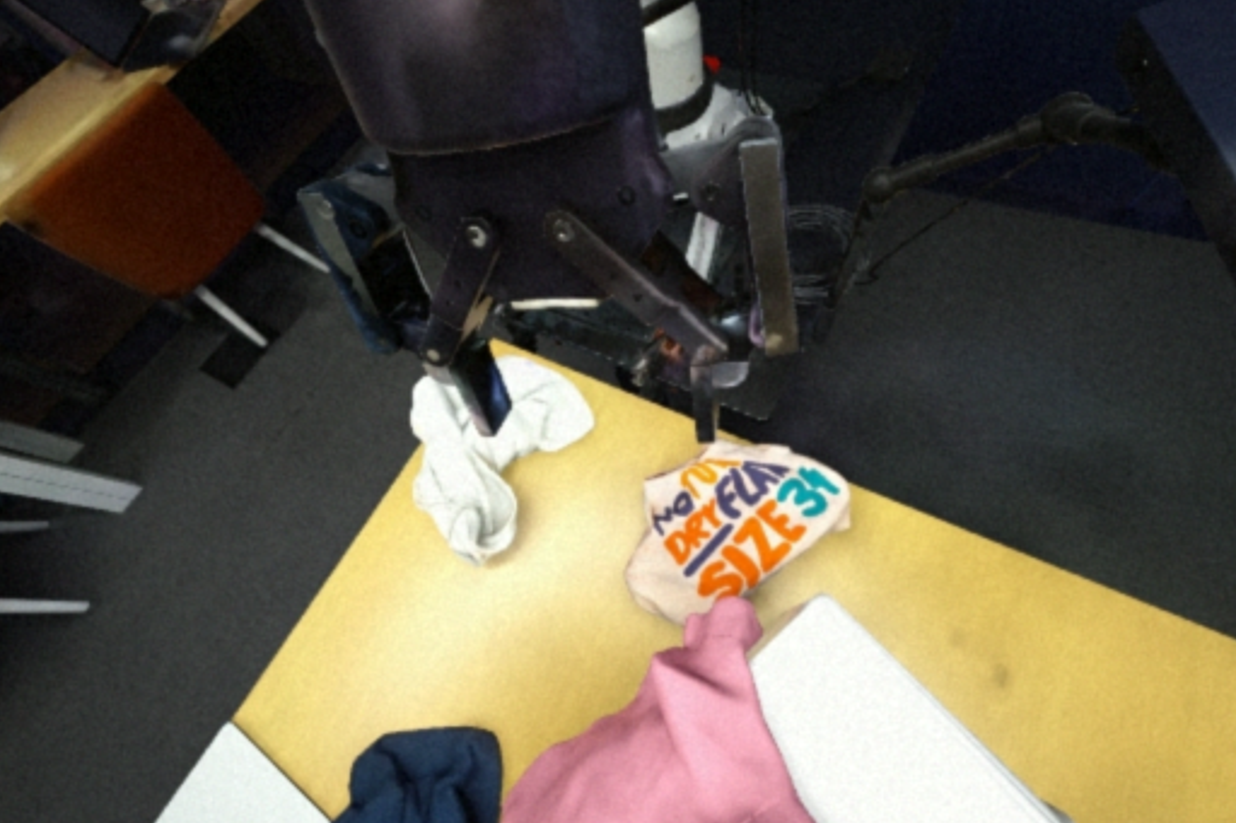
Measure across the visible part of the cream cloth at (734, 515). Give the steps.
Real span: about 26.4 cm
Endpoints: (625, 577), (823, 465)
Apparent span = sqrt((823 - 625)^2 + (577 - 465)^2) = 227 px
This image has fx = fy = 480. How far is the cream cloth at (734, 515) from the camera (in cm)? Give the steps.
Distance = focal length * real span / apparent span = 480 * 26.4 / 227 = 55.8 cm
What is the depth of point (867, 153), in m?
0.81
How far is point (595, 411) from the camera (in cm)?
70.1
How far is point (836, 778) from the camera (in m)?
0.27
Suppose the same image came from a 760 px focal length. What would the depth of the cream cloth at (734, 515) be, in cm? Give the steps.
Distance = focal length * real span / apparent span = 760 * 26.4 / 227 = 88.4 cm
